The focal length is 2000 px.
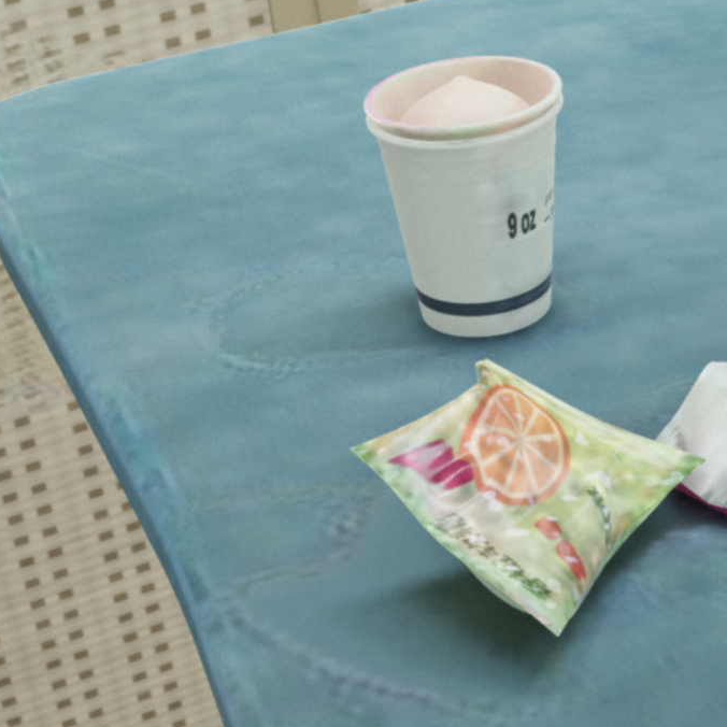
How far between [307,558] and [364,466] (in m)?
0.06

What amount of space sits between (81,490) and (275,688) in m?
0.91

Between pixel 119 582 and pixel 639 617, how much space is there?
38.20 inches

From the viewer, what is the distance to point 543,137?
73.4 centimetres

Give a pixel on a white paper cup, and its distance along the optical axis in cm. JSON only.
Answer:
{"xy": [501, 230], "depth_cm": 74.1}

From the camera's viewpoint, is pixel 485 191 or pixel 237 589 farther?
pixel 485 191

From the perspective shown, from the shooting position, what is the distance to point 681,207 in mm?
848

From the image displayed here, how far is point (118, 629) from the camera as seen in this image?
5.055 ft

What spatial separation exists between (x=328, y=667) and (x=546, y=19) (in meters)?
0.57

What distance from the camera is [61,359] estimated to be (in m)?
0.83

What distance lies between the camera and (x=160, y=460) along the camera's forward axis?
2.347ft

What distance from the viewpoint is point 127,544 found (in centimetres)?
151.4

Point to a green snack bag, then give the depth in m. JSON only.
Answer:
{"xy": [517, 499], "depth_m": 0.598}

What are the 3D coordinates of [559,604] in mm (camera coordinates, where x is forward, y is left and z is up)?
(574, -56, -69)

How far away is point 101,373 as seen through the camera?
0.78 meters

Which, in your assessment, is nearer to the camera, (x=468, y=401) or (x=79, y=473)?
(x=468, y=401)

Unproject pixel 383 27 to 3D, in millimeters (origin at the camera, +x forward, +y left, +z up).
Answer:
(1108, -11, 187)

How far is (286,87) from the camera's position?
3.419 ft

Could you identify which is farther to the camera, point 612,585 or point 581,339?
point 581,339
